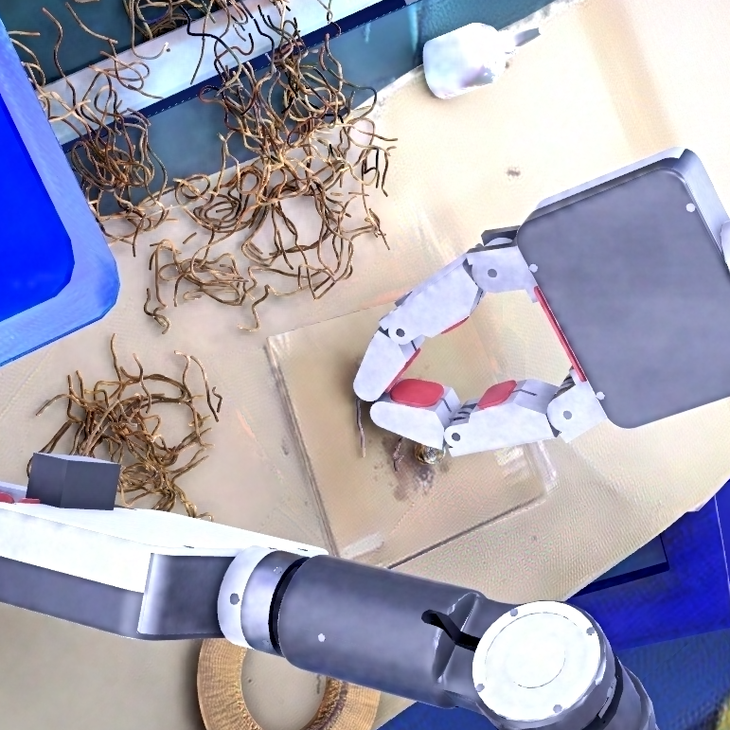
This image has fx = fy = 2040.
I need the actual distance from the surface at (295,377) to the ribbed brown ring near (353,707), not the on-screen one. Use cm. 21 centimeters
Estimate the distance from the camera to the ribbed brown ring near (353,707). Use cm. 128 centimeters
At what distance from the camera does the white glue bottle near (450,77) appear (cm)? 136 centimeters
Which lies at a shorter distance from the camera: the surface at (295,377) or the surface at (680,662)? the surface at (295,377)
The surface at (215,614) or the surface at (187,356): which one is nearer the camera? the surface at (215,614)
